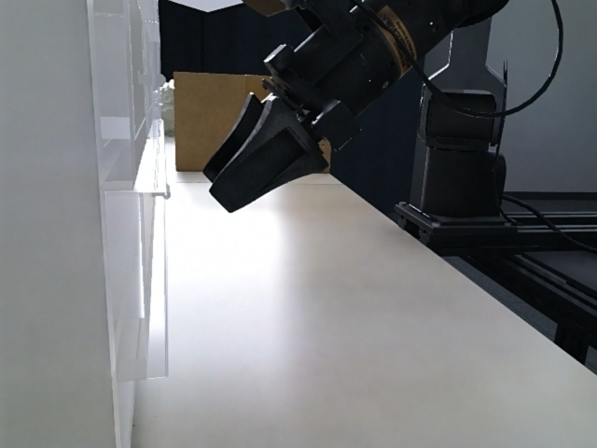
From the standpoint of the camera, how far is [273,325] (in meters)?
0.39

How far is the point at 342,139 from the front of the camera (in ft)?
0.90

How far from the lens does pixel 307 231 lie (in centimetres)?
64.5

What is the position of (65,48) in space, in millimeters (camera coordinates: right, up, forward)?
(-70, 53, 147)

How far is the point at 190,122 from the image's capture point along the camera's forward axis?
39.59 inches

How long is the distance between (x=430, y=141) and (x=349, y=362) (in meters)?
0.36

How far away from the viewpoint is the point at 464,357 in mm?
351

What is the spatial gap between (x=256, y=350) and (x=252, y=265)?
171 mm

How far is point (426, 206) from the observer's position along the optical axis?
62.9cm

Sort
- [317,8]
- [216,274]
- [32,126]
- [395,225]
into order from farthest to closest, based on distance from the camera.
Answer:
1. [395,225]
2. [216,274]
3. [317,8]
4. [32,126]

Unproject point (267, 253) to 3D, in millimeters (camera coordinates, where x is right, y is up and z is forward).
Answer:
(-35, -33, 552)

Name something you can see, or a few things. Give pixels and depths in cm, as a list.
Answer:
- black cable (535, 212): 63.5 cm

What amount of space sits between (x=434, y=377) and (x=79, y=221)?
251mm

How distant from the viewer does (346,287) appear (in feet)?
1.53

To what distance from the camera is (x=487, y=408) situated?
0.29 meters

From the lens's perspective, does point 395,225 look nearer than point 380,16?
No

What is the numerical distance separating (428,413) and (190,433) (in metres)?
0.14

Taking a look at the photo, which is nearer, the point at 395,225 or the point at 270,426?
the point at 270,426
